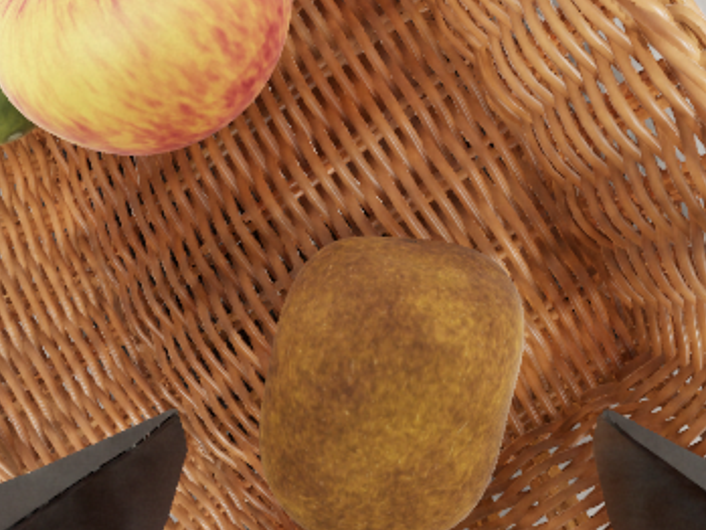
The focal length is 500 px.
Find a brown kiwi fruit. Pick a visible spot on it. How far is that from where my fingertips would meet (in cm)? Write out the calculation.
Where the fingertips would meet: pixel (388, 448), depth ~ 9.4 cm
Brown kiwi fruit: pixel (446, 348), depth ~ 8.4 cm
Forward = object depth - fingertip depth = 8.4 - 9.4 = -1.0 cm
Right of the fingertips ~ 1.0 cm
Down from the fingertips ~ -2.1 cm
Straight-line distance = sqrt(forward**2 + right**2 + down**2) = sqrt((-1.0)**2 + 1.0**2 + (-2.1)**2) = 2.5 cm
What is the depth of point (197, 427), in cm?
13.8
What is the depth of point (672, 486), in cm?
6.4
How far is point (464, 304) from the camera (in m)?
0.09
